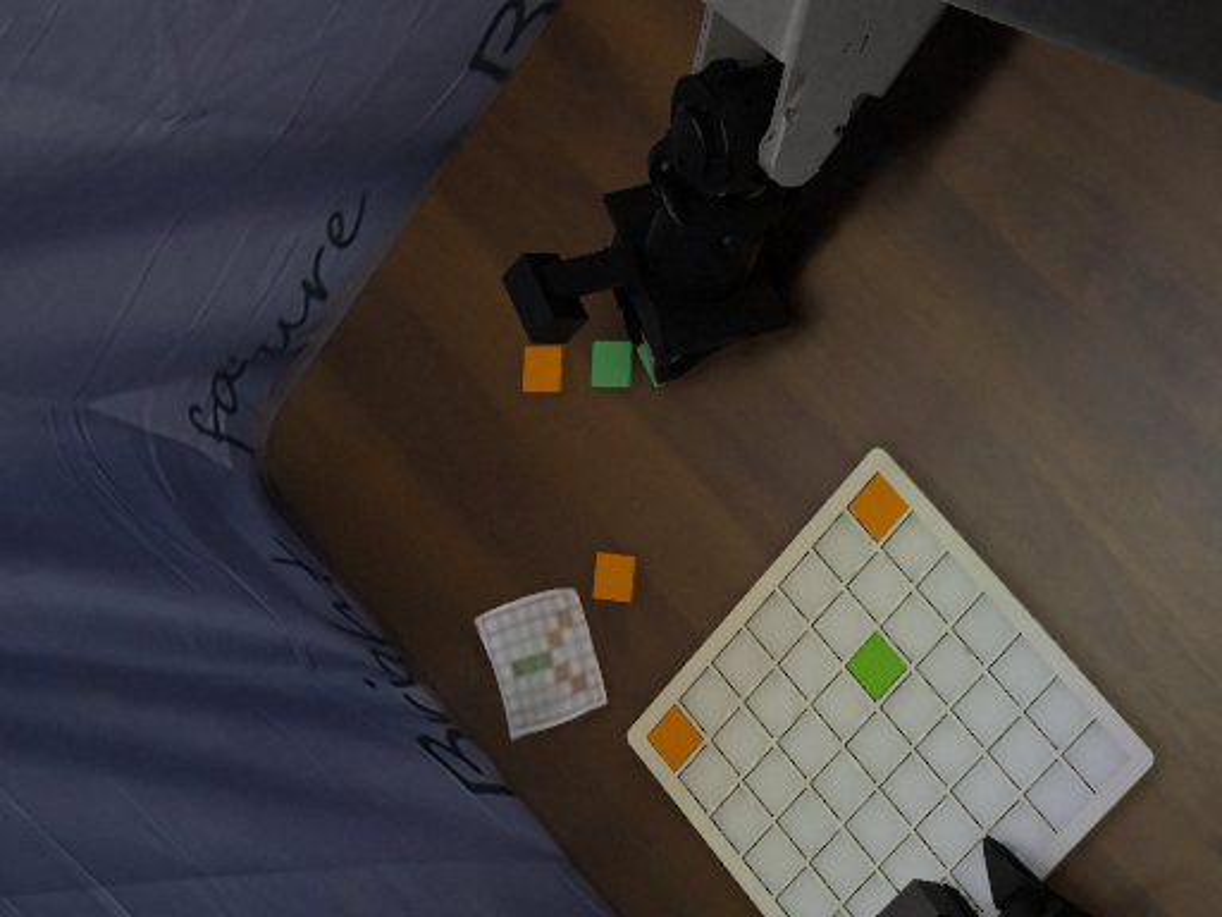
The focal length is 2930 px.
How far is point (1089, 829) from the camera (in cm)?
147.3
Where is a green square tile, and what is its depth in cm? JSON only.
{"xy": [884, 672], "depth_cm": 154.3}
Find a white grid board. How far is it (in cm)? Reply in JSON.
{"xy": [843, 813], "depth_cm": 155.7}
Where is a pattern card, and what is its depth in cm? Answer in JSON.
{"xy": [557, 655], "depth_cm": 166.9}
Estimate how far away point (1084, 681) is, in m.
1.478
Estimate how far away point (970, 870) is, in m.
1.513
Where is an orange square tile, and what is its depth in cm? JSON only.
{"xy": [619, 581], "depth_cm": 164.4}
